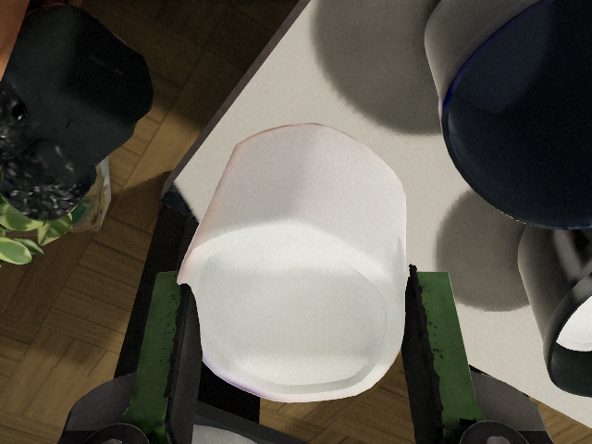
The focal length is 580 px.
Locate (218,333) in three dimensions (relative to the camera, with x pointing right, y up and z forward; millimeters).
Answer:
(-19, -27, 140)

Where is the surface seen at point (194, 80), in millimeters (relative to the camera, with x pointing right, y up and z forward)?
(-122, 171, 699)

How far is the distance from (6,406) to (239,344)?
121.0cm

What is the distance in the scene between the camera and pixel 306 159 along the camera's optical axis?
0.14 m

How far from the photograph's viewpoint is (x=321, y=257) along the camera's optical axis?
0.406ft

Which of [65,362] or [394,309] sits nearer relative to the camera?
[394,309]

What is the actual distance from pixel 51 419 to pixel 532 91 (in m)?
1.20

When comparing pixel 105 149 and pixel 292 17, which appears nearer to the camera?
pixel 292 17

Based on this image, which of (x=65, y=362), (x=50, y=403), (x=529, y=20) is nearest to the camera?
(x=529, y=20)

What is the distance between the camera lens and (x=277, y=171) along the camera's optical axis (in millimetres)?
132

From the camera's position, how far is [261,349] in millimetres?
143

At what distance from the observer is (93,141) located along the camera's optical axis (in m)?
0.48

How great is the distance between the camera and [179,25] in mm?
656

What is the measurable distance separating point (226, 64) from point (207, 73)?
0.03m

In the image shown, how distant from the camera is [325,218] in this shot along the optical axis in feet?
0.40

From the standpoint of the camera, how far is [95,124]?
46.6cm
